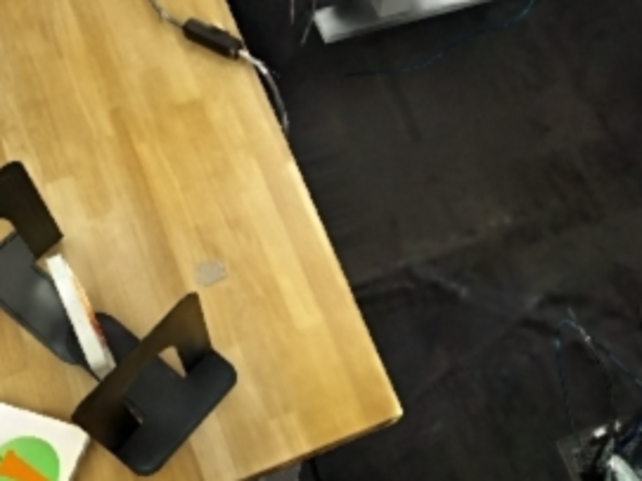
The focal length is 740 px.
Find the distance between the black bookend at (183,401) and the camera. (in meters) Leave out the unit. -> 0.64
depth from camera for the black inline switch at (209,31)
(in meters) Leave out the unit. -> 0.79
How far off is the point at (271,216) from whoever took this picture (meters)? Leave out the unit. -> 0.73
